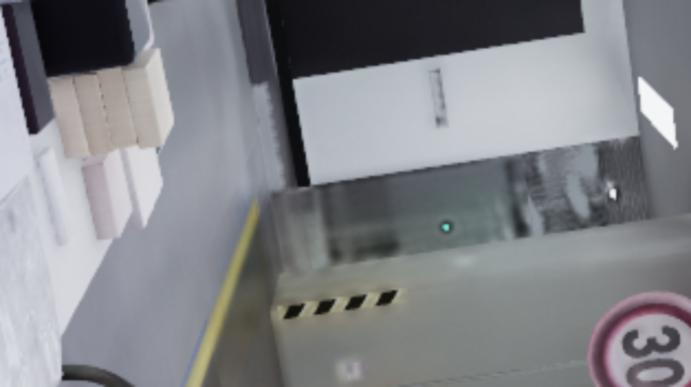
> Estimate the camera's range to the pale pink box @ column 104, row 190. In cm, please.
Looks like 176 centimetres.
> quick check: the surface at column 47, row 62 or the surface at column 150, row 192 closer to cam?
The closer one is the surface at column 47, row 62.
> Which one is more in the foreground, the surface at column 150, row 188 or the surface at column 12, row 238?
The surface at column 12, row 238.
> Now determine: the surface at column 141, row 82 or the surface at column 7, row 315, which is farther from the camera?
Farther: the surface at column 141, row 82
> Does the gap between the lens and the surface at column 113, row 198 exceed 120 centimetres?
Yes
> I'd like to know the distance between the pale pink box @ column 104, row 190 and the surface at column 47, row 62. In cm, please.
It's about 22 centimetres.
